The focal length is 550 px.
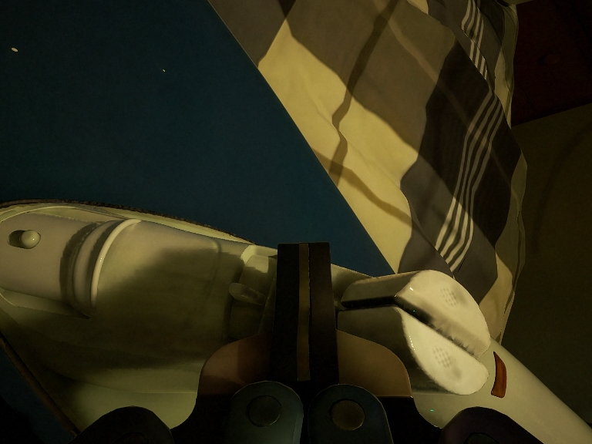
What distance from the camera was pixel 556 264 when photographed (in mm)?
1778

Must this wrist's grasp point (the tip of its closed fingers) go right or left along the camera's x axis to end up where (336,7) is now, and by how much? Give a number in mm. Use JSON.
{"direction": "right", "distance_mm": 28}

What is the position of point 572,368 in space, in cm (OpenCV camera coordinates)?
(81.2, 42.9, 160.4)

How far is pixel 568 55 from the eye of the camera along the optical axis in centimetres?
171.5

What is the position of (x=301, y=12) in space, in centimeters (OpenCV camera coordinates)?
(0.4, -14.6, 38.1)

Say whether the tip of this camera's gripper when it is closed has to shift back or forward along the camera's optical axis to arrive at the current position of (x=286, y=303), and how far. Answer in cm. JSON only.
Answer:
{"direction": "back", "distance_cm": 2.2}

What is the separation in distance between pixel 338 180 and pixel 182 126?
14.9 cm

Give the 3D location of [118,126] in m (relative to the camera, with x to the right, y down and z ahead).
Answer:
(-0.070, -0.038, 0.216)

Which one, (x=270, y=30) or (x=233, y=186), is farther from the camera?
(x=270, y=30)

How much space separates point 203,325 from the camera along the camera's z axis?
13.0cm

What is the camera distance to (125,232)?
0.142 m

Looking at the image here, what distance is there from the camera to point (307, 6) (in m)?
0.386

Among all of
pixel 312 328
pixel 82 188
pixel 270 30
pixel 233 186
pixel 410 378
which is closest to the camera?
pixel 312 328

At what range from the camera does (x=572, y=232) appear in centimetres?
179.3

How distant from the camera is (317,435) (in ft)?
0.254

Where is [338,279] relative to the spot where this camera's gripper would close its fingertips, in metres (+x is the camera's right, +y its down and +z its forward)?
(0.009, 0.003, 0.012)

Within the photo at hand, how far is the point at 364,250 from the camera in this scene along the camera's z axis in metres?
0.330

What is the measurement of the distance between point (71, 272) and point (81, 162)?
7.7 cm

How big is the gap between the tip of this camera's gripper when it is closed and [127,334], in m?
0.048

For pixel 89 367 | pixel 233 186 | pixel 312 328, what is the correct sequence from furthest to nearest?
pixel 233 186, pixel 89 367, pixel 312 328

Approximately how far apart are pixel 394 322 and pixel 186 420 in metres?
0.051

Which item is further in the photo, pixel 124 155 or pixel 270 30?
pixel 270 30

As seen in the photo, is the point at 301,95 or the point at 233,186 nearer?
the point at 233,186

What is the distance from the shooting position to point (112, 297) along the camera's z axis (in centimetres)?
13.4

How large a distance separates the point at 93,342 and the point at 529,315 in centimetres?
183.3

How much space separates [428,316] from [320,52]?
0.297 meters

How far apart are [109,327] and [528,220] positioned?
1984mm
